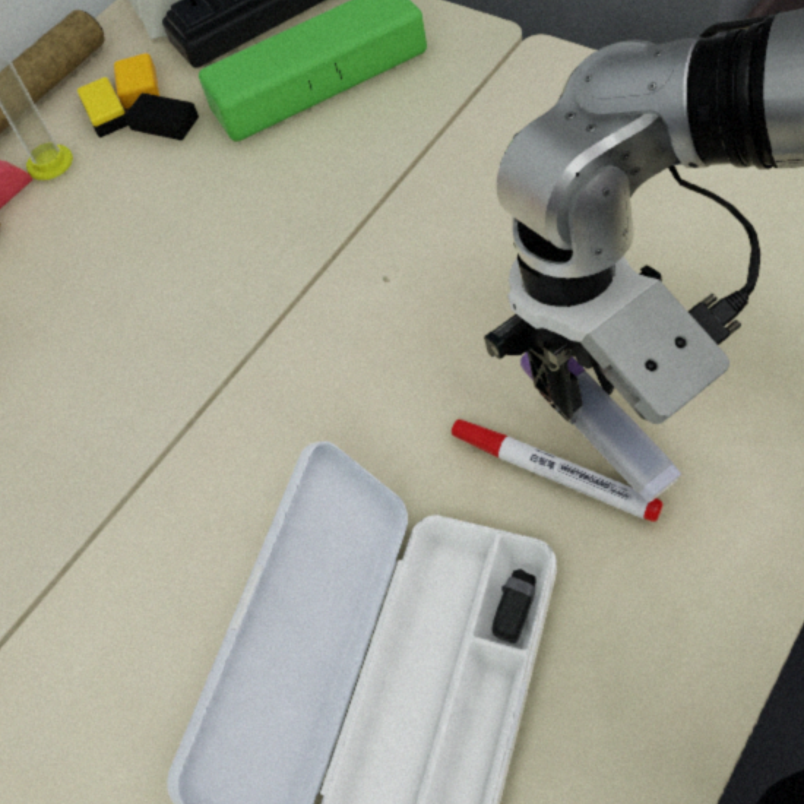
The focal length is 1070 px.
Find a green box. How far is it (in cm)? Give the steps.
Location: (281, 63)
Edge pixels: (210, 110), (419, 9)
Apparent span = √((419 - 210)² + (110 - 9)²) = 232 px
True span ≈ 19.3 cm
Depth = focal length × true span / apparent span = 1070 × 19.3 / 232 = 89.0 cm
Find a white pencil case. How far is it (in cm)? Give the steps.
Location: (279, 686)
Edge pixels: (231, 619), (515, 737)
Apparent span = √((515 - 231)² + (737 - 619)²) = 308 px
True span ≈ 16.1 cm
Depth = focal length × true span / apparent span = 1070 × 16.1 / 308 = 55.9 cm
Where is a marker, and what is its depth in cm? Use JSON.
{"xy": [608, 420], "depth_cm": 63.3}
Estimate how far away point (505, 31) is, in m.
0.93
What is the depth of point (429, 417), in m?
0.71
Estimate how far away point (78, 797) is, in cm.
59.0
